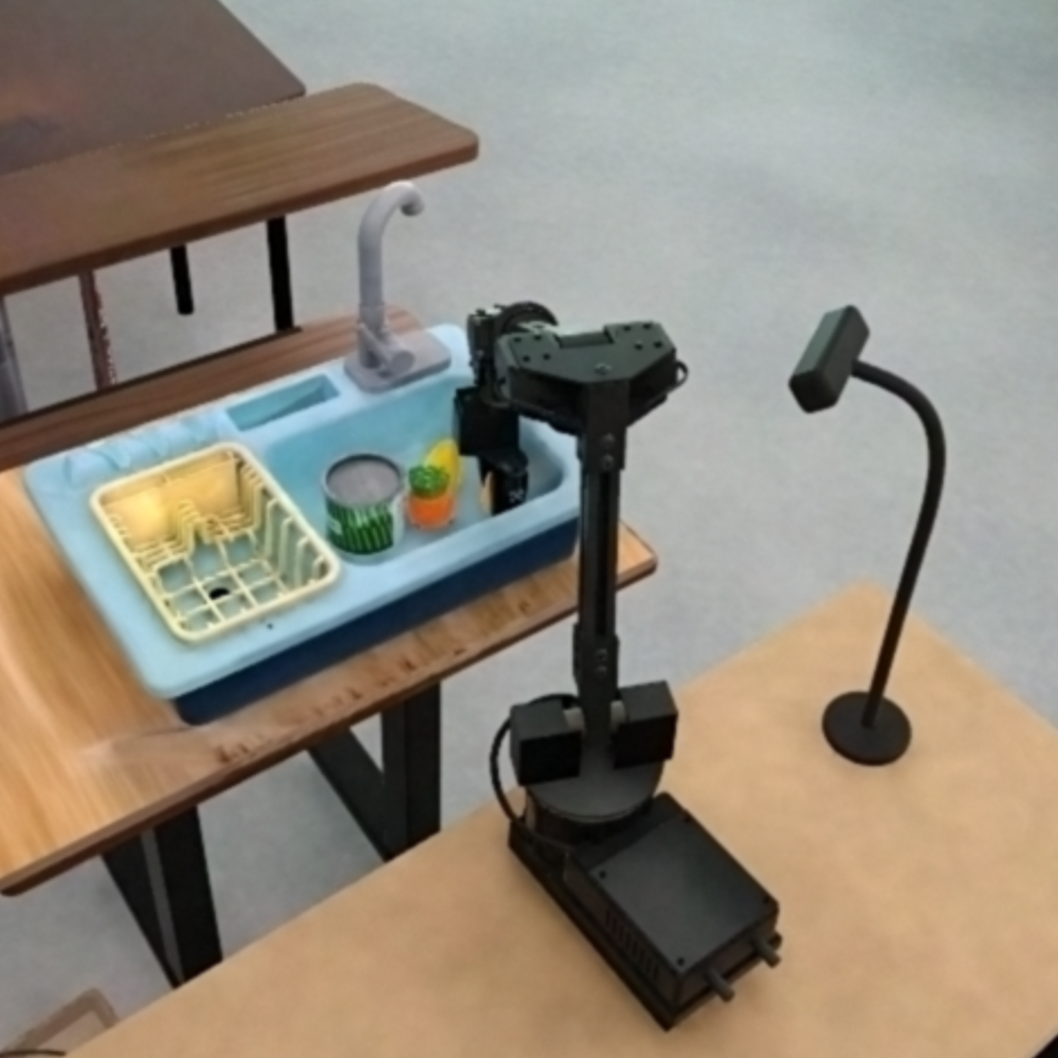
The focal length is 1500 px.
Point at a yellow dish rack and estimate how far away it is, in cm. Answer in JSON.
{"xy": [169, 495], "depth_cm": 116.1}
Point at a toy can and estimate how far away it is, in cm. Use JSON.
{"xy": [376, 529], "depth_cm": 118.4}
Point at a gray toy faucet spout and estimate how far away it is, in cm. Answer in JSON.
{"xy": [405, 194], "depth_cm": 123.0}
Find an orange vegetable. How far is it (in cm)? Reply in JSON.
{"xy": [423, 499], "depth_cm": 121.9}
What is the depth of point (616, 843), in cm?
100.7
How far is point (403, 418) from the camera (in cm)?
129.1
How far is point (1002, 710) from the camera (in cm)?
123.7
